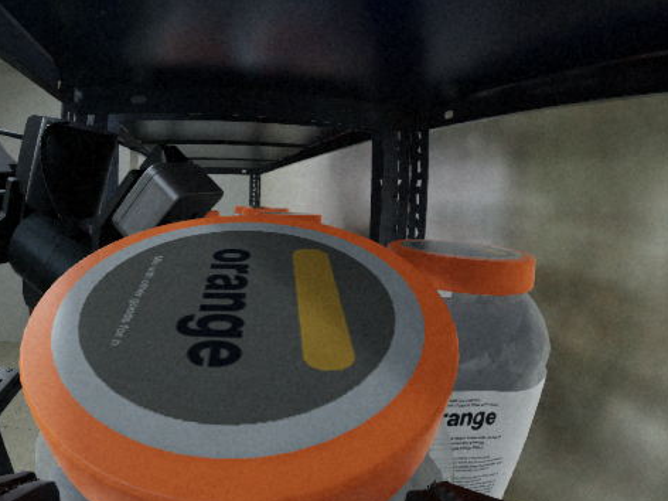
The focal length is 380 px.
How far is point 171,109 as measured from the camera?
341 millimetres

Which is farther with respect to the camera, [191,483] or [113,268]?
[113,268]

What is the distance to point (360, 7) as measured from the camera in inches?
7.53

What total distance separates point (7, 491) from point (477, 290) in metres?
0.223

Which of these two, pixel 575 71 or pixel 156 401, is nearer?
pixel 156 401

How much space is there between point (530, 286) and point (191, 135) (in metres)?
0.643

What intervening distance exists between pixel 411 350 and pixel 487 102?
1.077ft

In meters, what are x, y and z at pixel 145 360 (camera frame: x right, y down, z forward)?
(-0.036, 0.021, 0.065)

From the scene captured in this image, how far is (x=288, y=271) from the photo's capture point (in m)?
0.101

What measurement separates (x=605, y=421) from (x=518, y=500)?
0.287 metres

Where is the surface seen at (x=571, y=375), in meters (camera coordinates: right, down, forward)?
(0.443, 0.219, 0.586)

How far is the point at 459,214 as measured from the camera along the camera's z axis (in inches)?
36.41

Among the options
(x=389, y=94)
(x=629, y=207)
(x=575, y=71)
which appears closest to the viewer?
(x=575, y=71)

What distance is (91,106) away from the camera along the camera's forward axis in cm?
30.8

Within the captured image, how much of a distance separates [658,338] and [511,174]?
0.444 m

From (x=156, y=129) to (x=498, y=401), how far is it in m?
0.635

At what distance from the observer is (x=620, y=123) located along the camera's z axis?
1.594 feet

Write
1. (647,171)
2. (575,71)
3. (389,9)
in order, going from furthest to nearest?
(647,171), (575,71), (389,9)

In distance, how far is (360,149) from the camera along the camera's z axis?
1.476m

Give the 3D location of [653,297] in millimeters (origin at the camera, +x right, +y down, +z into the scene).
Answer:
(495, 66, 444)

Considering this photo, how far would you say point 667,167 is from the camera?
0.414m

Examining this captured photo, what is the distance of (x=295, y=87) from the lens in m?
0.363

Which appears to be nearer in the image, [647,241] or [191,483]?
[191,483]
